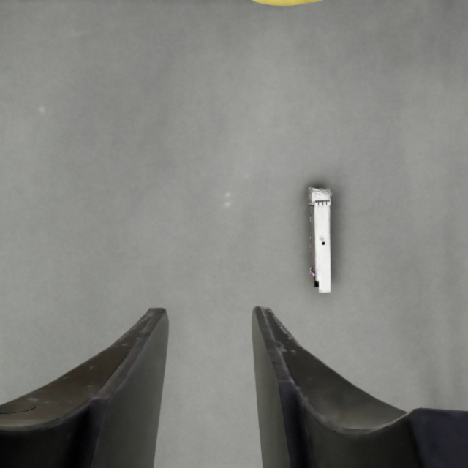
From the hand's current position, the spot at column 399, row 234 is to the right.
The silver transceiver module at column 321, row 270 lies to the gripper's right.
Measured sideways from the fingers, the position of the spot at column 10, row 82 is 4.4 in to the left.
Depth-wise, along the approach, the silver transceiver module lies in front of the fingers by 2.6 in.
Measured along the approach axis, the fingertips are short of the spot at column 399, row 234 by 3.5 in.
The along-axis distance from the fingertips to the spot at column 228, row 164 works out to 4.5 in.
